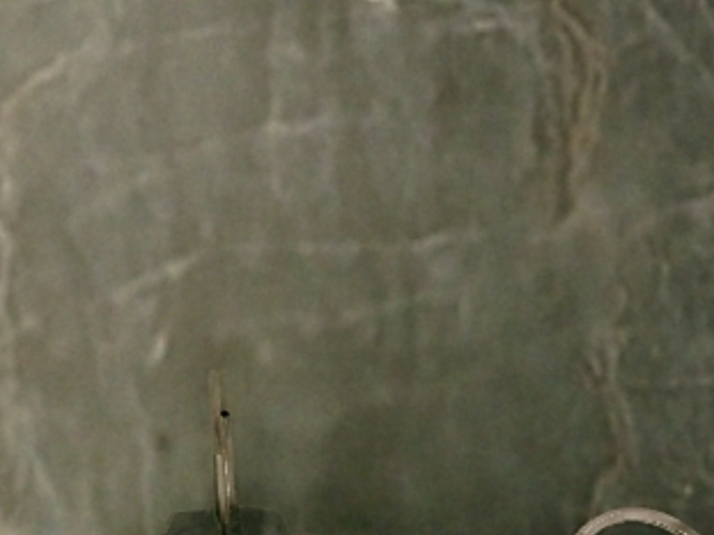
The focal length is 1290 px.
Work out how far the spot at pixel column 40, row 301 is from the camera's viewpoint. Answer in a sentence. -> I'd estimate 17.4 cm.
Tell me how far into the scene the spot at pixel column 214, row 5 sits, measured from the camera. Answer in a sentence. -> It's about 18.0 cm away.
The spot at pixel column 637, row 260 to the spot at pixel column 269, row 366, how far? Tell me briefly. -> 5.2 cm or so.
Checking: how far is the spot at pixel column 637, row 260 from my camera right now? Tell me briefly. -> Roughly 18.2 cm from the viewpoint.
